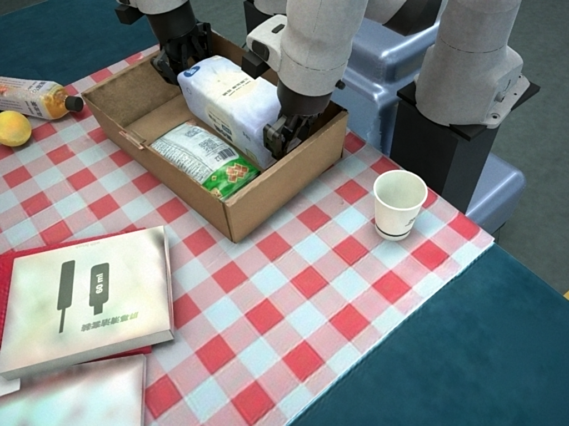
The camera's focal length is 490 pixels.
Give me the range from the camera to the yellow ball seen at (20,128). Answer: ~33.9 inches
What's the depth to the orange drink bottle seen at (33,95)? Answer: ~35.1 inches
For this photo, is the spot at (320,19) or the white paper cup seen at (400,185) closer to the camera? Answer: The spot at (320,19)
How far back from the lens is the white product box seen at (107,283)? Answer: ~25.9 inches
